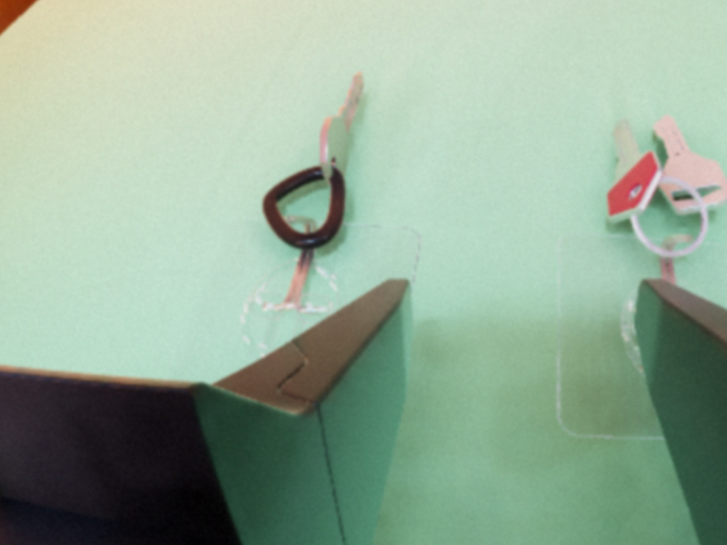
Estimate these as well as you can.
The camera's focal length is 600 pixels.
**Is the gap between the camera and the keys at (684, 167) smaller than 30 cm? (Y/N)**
Y.

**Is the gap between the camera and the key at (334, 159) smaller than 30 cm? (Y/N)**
Y.

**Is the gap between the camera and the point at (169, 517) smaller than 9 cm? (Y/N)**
Y.

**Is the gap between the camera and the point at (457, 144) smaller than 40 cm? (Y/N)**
Y.

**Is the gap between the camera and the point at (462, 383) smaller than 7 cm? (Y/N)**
N.

